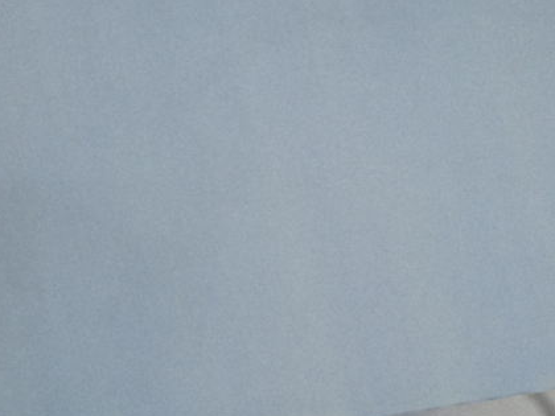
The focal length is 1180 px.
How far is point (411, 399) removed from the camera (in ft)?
0.716

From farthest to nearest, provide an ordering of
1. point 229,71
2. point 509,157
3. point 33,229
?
point 33,229
point 229,71
point 509,157

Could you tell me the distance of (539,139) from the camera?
0.659ft

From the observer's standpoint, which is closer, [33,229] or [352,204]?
[352,204]

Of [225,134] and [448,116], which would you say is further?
[225,134]

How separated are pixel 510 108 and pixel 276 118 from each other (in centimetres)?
4.7

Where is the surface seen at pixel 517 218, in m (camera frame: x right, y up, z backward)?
(0.041, -0.002, -0.204)

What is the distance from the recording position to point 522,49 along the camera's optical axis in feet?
0.659

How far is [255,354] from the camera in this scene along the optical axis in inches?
9.25

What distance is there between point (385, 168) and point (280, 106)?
0.081 feet

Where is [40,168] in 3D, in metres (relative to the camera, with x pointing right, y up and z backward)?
(-0.052, 0.009, -0.259)

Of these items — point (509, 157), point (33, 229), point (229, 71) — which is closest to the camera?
point (509, 157)

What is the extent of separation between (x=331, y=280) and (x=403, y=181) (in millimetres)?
25

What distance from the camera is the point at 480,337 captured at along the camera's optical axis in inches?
8.27

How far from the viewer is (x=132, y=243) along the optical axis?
0.248m

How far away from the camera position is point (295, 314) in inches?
9.03

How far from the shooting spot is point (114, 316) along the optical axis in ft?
0.830

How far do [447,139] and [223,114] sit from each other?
4.7cm

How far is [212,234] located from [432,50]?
5.9 cm

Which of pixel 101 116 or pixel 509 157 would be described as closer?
pixel 509 157

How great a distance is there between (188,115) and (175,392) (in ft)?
0.190

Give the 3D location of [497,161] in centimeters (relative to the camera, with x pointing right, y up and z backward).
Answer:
(3.8, 0.8, -20.5)

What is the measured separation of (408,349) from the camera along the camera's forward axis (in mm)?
217
